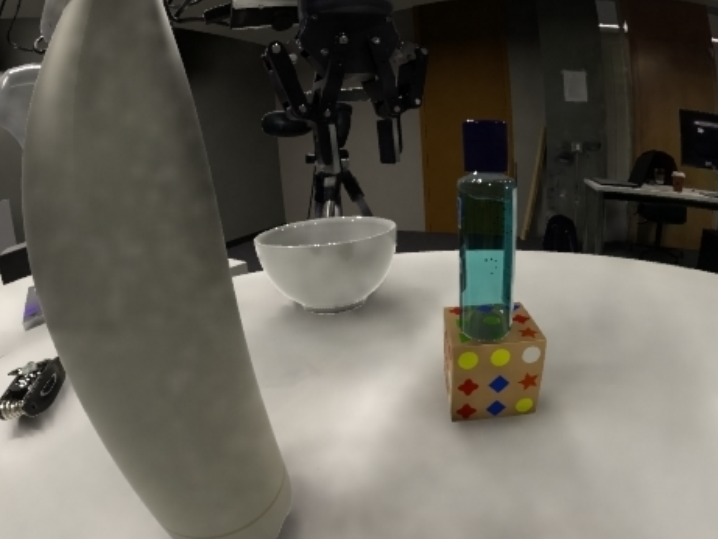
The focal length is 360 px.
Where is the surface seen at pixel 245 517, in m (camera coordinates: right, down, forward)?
(-0.045, 0.092, 0.107)

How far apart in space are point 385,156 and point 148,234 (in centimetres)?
23.4

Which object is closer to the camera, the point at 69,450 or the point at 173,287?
the point at 173,287

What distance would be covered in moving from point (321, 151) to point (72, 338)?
21.4 centimetres

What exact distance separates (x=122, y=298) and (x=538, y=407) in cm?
22.1

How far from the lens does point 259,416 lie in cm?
12.0

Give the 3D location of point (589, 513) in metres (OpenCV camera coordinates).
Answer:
(0.102, 0.113, 0.111)

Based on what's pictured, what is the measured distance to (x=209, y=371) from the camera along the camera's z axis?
0.096 metres

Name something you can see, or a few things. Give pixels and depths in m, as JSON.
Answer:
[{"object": "bowl", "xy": [337, 281], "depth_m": 0.323}, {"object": "transparent teal bottle", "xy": [492, 237], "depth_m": 0.160}, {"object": "grey metal bottle", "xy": [123, 78], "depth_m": 0.069}, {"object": "patterned cube", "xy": [491, 365], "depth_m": 0.180}]

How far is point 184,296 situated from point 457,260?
460mm

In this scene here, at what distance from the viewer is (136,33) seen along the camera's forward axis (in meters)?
0.070

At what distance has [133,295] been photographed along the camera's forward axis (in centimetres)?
7.7

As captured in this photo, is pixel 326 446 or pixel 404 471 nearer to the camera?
pixel 404 471

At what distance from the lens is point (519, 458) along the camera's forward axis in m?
0.157

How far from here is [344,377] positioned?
25.5 centimetres

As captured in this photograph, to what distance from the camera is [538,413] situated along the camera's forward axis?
187 mm

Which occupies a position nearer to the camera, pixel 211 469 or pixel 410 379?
pixel 211 469

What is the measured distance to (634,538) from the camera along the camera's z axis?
0.292ft
